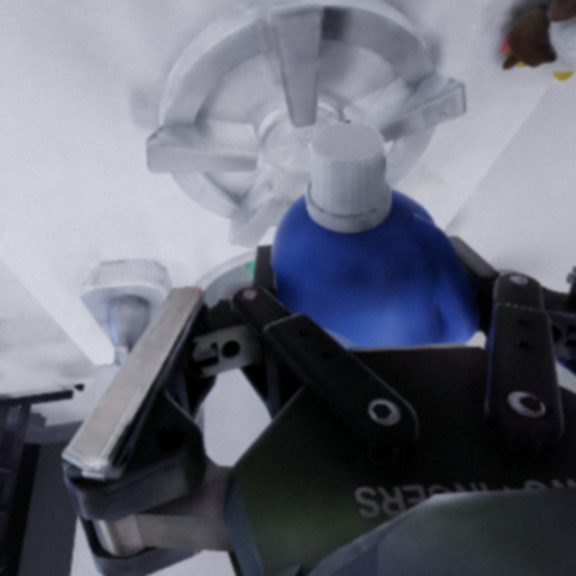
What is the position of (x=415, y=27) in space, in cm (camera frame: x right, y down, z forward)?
(5.1, -10.9, 15.0)

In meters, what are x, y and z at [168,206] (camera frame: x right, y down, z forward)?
(-0.071, -0.051, 0.225)

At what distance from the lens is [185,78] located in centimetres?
14.1

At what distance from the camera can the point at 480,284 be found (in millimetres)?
133

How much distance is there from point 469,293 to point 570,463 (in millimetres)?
61

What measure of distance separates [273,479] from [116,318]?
0.22 m

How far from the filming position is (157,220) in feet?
0.77

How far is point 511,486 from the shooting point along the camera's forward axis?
73mm

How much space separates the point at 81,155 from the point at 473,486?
0.640ft

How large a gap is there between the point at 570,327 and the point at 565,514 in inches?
3.78

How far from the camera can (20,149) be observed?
172mm

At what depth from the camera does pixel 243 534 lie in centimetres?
7.0

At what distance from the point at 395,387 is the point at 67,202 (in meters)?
0.20

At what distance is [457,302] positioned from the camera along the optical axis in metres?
0.13

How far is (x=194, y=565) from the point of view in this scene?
1.231ft

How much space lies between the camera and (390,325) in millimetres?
132

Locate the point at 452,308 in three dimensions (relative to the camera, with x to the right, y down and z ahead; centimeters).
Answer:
(5.1, 0.3, 13.1)

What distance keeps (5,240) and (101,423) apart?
0.21 metres
